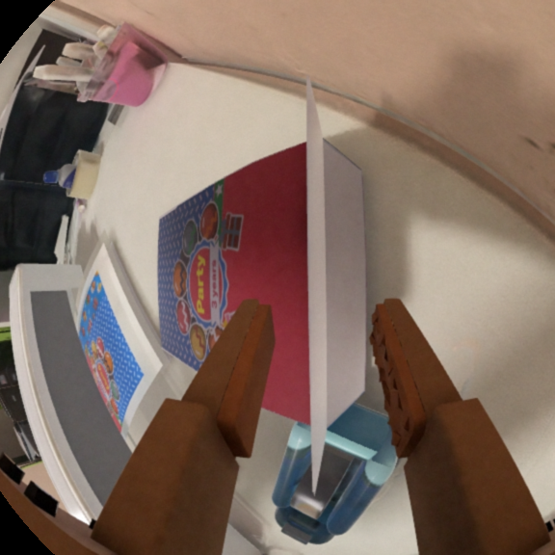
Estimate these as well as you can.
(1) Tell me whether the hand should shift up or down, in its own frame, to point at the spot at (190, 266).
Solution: down
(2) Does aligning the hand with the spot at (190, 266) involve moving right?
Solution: Nope
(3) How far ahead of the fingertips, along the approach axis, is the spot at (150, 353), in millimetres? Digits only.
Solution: 105
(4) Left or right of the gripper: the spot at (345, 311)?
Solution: right
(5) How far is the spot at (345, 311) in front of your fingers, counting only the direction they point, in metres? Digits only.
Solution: 0.044
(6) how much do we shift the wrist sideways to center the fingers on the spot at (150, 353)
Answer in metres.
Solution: 0.165 left
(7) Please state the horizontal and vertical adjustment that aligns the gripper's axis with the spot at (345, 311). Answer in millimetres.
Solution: 11 right and 25 down
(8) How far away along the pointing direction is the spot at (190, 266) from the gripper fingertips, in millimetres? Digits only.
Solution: 95
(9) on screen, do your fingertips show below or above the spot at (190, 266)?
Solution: Below
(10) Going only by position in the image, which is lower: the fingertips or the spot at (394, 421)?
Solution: The spot at (394, 421)
